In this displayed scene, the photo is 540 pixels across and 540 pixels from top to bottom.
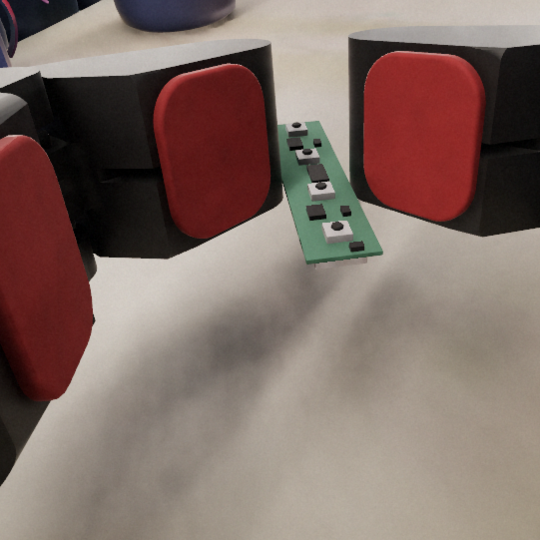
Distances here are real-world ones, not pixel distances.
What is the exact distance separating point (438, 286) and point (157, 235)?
92 mm

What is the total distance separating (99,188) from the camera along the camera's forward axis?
0.12 metres

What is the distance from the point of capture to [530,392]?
135mm

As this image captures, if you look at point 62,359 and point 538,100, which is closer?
point 62,359

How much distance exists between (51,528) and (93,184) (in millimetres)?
77

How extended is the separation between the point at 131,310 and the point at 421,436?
97 mm

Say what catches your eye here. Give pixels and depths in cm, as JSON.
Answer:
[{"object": "green circuit board", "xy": [316, 212], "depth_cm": 13.0}]

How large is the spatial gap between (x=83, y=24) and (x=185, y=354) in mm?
370

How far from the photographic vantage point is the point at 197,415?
0.462ft

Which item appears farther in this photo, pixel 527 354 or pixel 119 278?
pixel 119 278

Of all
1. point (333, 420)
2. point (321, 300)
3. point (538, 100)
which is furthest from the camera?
point (321, 300)

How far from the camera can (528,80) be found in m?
0.10

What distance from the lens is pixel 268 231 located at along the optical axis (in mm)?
201

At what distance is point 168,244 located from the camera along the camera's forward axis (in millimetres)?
120

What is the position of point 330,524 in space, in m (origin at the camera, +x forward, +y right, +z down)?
(0.114, 0.013, 0.055)

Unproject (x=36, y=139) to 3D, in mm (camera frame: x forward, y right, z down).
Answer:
(86, -35, -20)

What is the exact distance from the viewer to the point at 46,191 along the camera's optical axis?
0.08 m

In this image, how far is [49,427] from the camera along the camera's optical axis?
0.470 ft
